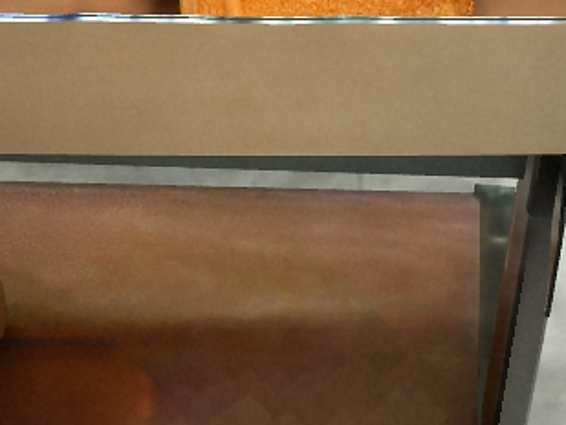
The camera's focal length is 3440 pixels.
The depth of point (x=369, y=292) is 2.7 m.
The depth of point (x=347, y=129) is 2.0 m.
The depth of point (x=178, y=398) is 2.6 m.
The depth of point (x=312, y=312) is 2.7 m.
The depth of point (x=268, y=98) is 1.9 m.
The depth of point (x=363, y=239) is 2.7 m.
